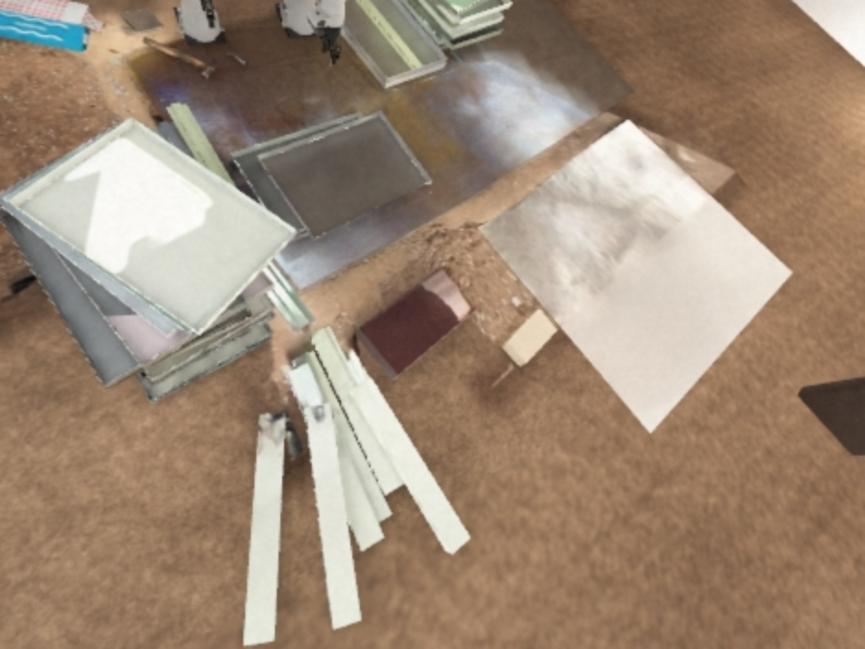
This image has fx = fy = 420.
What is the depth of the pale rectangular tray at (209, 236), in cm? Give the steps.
Physical size ≈ 62.9 cm
Edges: (69, 158), (249, 283)
Size in the image = √((249 − 69)² + (283 − 158)²) = 219 px
Depth = focal length × physical size ÷ size in the image = 420 × 62.9 ÷ 219 = 120.6 cm
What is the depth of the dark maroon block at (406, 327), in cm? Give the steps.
Physical size ≈ 42.7 cm
Edges: (372, 356), (457, 286)
Size in the image = √((457 − 372)² + (356 − 286)²) = 110 px
Depth = focal length × physical size ÷ size in the image = 420 × 42.7 ÷ 110 = 163.0 cm
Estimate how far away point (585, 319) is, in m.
1.881
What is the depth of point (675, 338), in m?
1.972
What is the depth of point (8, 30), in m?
1.659
